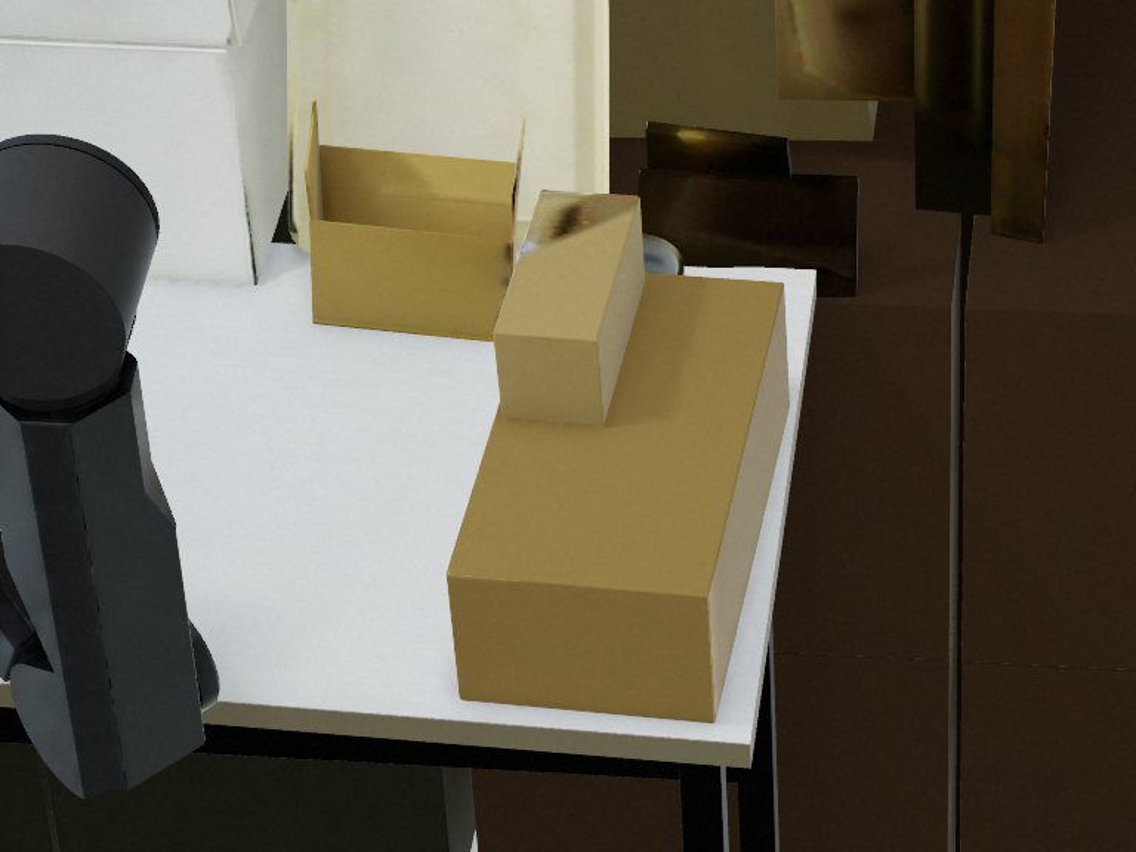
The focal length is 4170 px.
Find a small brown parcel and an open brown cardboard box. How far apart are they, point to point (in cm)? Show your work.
Small brown parcel: pixel (589, 259), depth ≈ 281.1 cm
Open brown cardboard box: pixel (454, 221), depth ≈ 308.8 cm
Difference across the image ≈ 10.6 cm
Depth difference = 308.8 - 281.1 = 27.7 cm
Total distance = √(difference across the image² + depth difference²) = √(10.6² + 27.7²) = 29.7 cm
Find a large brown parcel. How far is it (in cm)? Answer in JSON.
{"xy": [621, 556], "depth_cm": 269.0}
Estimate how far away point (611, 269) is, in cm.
280.1
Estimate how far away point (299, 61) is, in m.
3.10
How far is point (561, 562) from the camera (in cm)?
268.9
